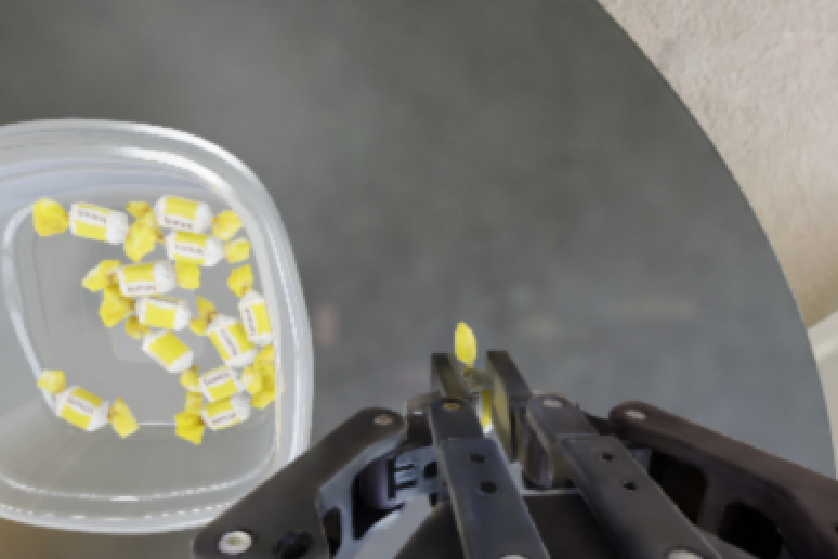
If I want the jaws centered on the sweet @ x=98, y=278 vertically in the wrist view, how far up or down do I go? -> Moving 2.0 centimeters up aligns it.
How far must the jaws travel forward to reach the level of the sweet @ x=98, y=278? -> Estimated 7.1 centimeters.
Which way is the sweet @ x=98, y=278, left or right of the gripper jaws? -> Left, that's it.
